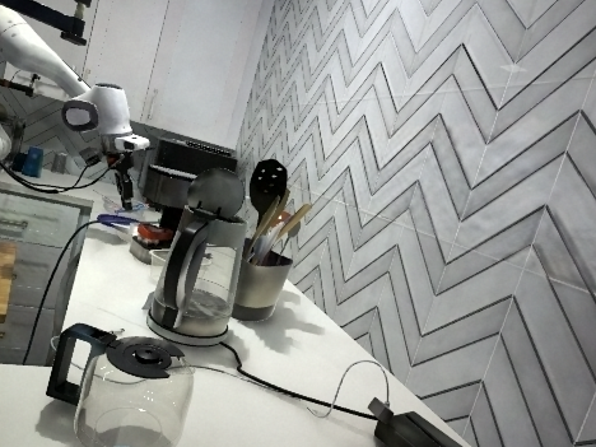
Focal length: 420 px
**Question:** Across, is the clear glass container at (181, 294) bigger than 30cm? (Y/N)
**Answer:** N

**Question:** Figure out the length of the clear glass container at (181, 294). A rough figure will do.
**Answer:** Roughly 30cm.

